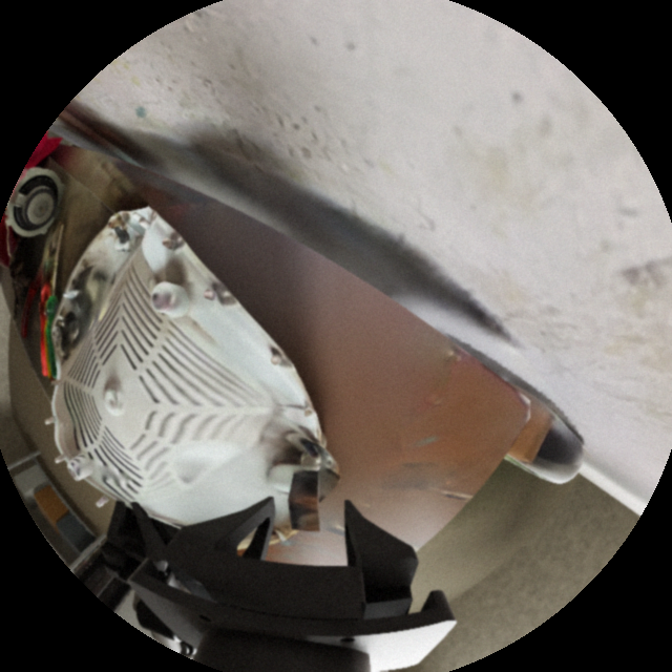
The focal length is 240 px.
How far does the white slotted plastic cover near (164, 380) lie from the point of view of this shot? 12.9 cm.
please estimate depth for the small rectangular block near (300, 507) 11.9 cm.
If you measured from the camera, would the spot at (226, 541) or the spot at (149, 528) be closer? The spot at (226, 541).
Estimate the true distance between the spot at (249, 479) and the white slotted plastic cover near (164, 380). 9.7 cm.
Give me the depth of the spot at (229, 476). 15.4 cm.
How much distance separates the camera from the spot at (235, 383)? 14.2 cm.
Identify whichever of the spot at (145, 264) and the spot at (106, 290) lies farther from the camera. The spot at (106, 290).
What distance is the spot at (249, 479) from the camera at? 15.8 cm.
